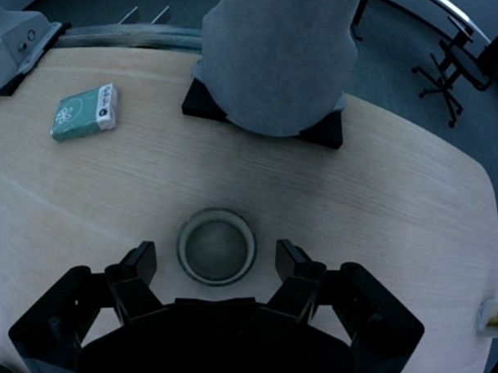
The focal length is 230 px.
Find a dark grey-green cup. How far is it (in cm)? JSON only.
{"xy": [219, 248], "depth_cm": 18.2}
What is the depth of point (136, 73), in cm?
27.2
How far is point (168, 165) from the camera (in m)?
0.22
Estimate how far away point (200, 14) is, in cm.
156.6
